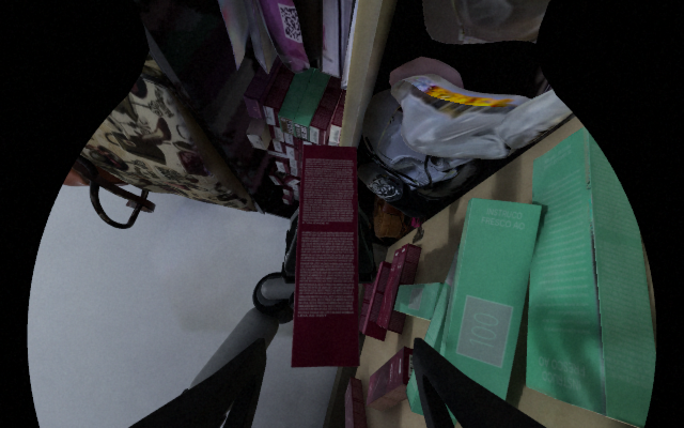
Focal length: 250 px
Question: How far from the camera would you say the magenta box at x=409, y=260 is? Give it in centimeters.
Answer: 51.4

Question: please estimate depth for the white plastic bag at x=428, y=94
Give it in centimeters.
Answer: 28.2

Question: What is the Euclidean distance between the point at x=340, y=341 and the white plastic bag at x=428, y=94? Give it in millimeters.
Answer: 263

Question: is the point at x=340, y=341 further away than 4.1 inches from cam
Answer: Yes

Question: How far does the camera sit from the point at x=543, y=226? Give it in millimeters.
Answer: 187

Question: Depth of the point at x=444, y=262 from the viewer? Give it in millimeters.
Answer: 401

